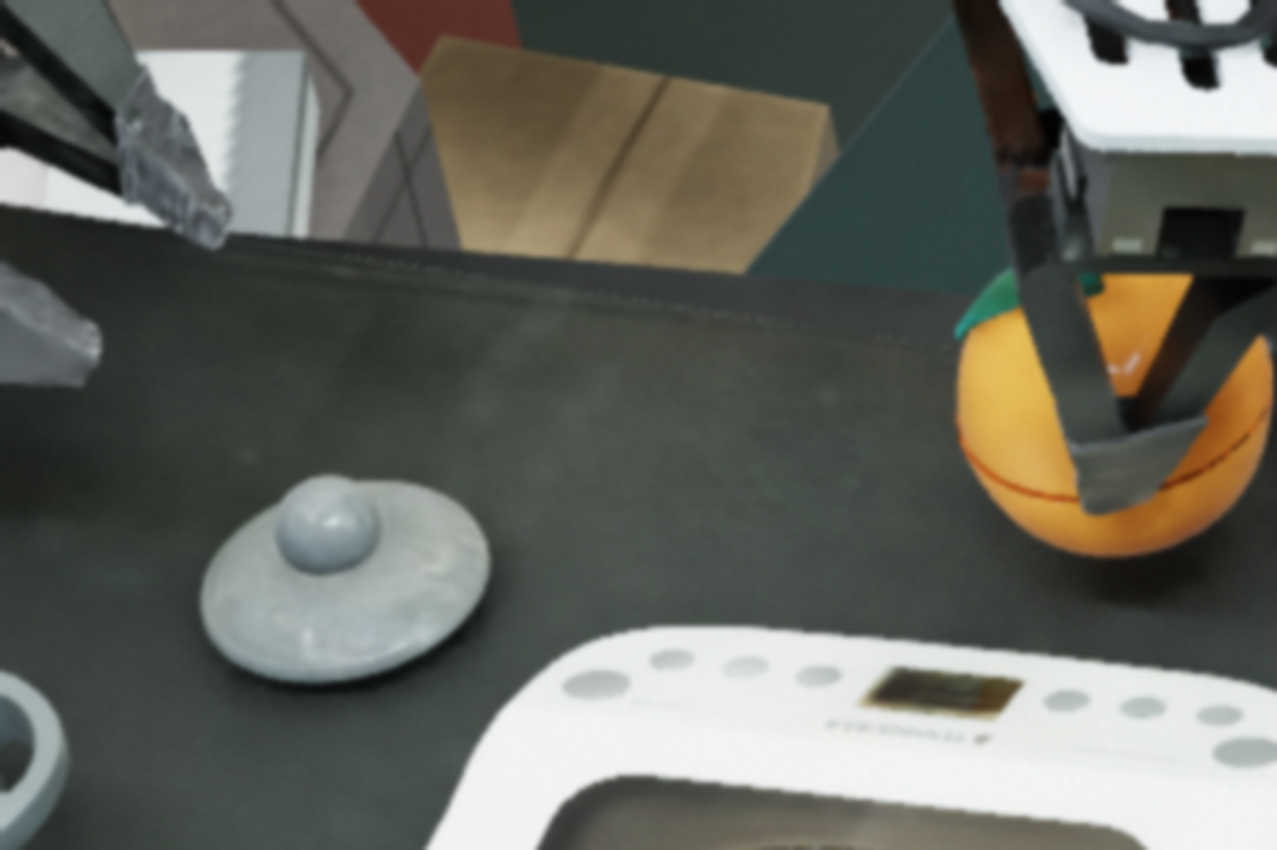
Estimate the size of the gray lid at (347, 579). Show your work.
Real span ≈ 5.7 cm
Edge pixels: (203, 579), (486, 579)
Span in the image = 486 - 203 = 283 px
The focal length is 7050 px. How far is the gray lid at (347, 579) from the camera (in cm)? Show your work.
Depth = focal length * real span / span in the image = 7050 * 5.7 / 283 = 142.0 cm
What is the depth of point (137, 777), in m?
1.348
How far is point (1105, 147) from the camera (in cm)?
118.6
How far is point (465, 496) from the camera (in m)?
1.396
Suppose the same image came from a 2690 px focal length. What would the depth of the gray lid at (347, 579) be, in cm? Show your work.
Depth = focal length * real span / span in the image = 2690 * 5.7 / 283 = 54.2 cm
